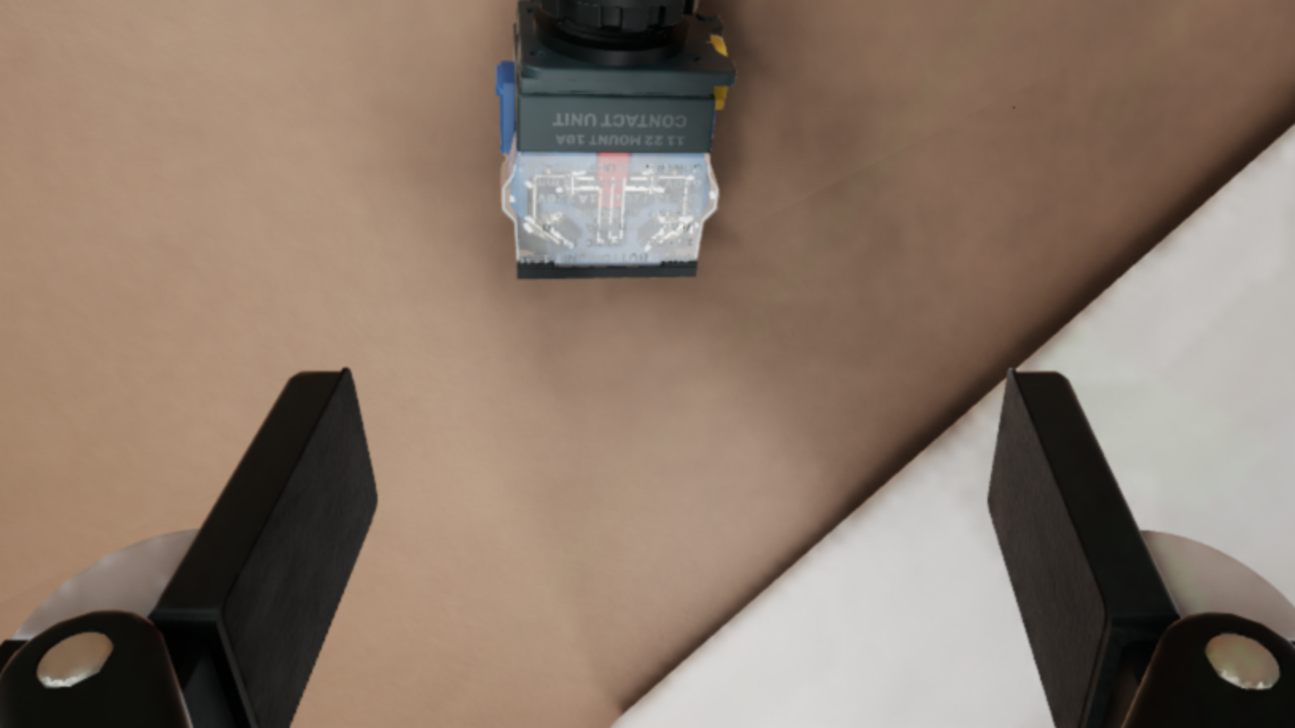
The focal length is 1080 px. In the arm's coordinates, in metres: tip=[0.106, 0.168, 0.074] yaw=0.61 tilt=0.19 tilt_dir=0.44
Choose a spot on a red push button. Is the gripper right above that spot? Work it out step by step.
Red push button: at (588, 160)
Where the gripper would land: (631, 187)
Offset right in the image ~ -0.007 m
Offset up in the image ~ 0.006 m
Image right, in the arm's axes = (cos(yaw), sin(yaw)) = (cos(0.61), sin(0.61)) = (0.820, 0.573)
Image up, in the arm's axes = (-sin(yaw), cos(yaw)) = (-0.573, 0.820)
Move = offset right * image right + offset up * image up = -0.007 * (0.820, 0.573) + 0.006 * (-0.573, 0.820) = (-0.009, 0.001) m
Target = tip + move = (0.106, 0.168) + (-0.009, 0.001) = (0.097, 0.169) m
Length of the move = sqrt((-0.009)**2 + 0.001**2) = 0.009 m
Lined up (within 0.02 m)? 0.009 < 0.02, so yes
